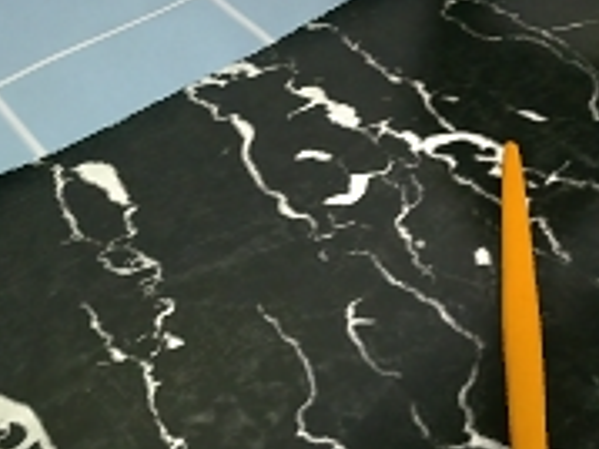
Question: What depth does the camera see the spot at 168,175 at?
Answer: In camera coordinates, the spot at 168,175 has a depth of 0.281 metres.

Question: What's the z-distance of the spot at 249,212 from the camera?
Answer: In camera coordinates, the spot at 249,212 has a depth of 0.263 metres.

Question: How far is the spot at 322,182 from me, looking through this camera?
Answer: The spot at 322,182 is at a depth of 0.265 metres.

